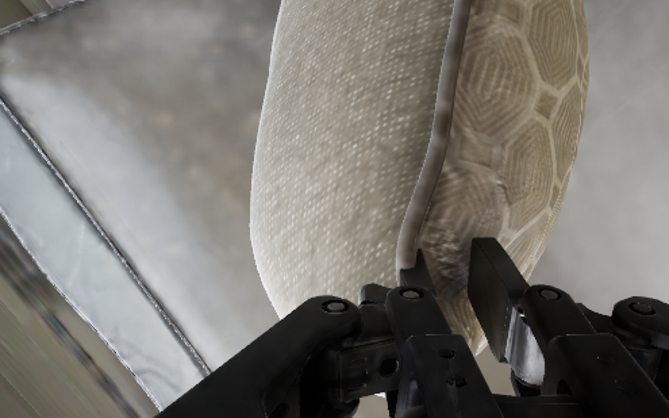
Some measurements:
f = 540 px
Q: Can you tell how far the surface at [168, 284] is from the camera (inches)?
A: By my estimate, the surface at [168, 284] is 20.7 in from the camera.
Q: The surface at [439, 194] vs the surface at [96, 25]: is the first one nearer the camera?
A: yep
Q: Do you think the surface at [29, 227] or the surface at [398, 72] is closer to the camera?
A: For the surface at [29, 227] versus the surface at [398, 72], closer to the camera is the surface at [398, 72].
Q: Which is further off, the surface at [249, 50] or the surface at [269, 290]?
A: Looking at the surface at [249, 50] and the surface at [269, 290], the one further back is the surface at [249, 50].
